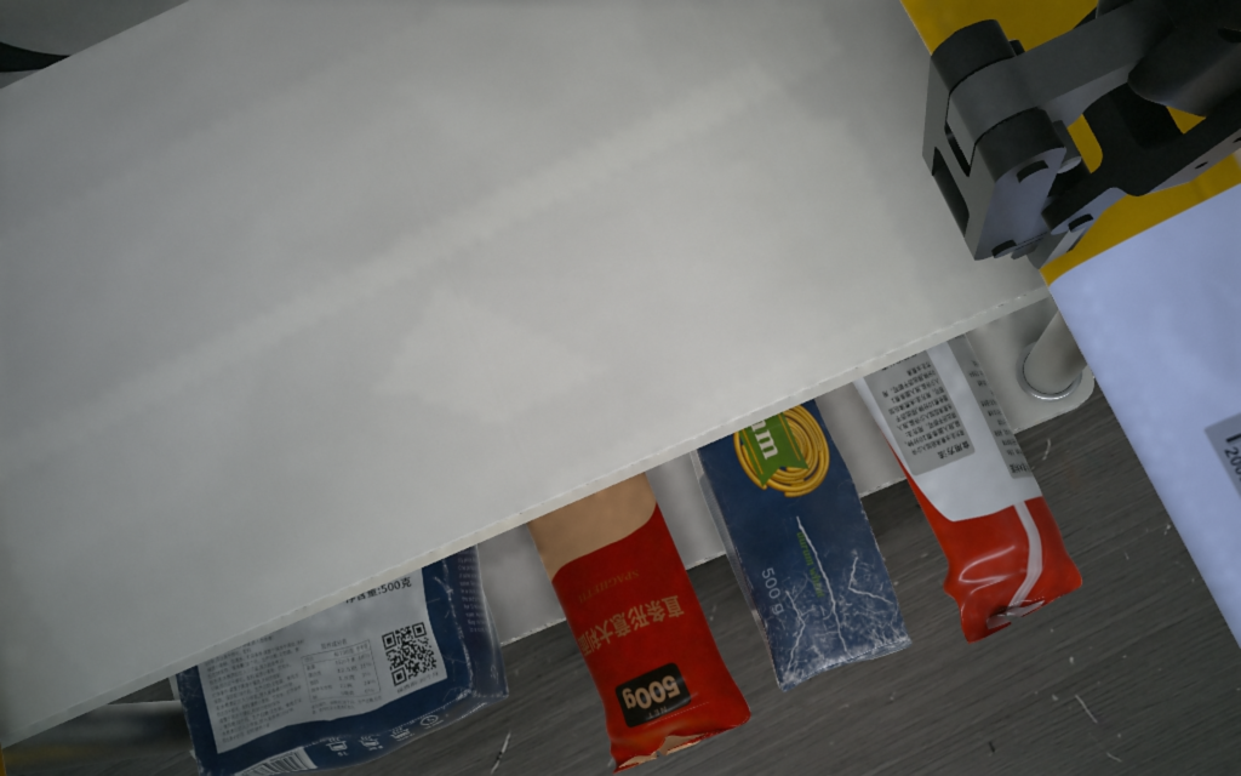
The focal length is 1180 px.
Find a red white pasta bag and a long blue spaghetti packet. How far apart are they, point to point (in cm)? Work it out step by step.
Red white pasta bag: pixel (1019, 558), depth ≈ 53.8 cm
Long blue spaghetti packet: pixel (823, 617), depth ≈ 54.4 cm
Gap in the image plane ≈ 9.2 cm
Depth gap = 54.4 - 53.8 = 0.6 cm
Straight-line distance = √(gap in the image plane² + depth gap²) = √(9.2² + 0.6²) = 9.2 cm
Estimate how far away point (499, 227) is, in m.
0.344
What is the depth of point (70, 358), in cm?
35.6
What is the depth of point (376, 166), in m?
0.354
